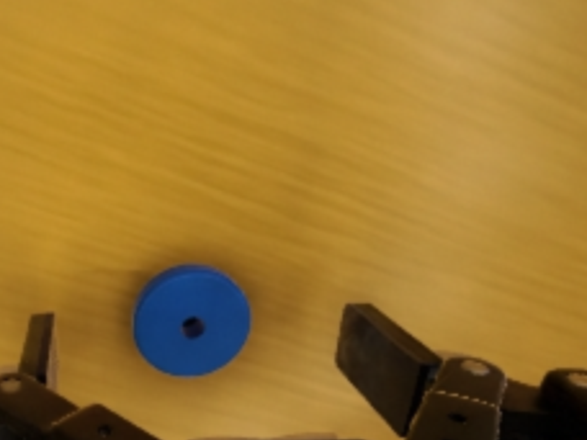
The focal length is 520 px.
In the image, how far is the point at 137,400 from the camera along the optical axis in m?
0.171

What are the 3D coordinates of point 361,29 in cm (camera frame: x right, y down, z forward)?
(1.2, -5.0, 16.7)

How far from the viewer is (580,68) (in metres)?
0.195

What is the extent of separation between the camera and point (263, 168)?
167 mm

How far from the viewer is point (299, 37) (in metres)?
0.161

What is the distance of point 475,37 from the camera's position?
0.591 feet

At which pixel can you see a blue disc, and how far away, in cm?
(155,299), 15.4 cm

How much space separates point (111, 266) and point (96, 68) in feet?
0.189

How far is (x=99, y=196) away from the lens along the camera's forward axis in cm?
14.9

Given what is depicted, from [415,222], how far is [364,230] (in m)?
0.016

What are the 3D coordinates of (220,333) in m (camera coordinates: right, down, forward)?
(-0.025, 0.036, 0.165)

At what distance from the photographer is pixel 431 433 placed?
0.319 feet

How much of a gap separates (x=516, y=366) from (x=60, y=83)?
185 millimetres

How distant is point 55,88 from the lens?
13.7cm

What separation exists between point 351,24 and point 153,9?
0.054 m
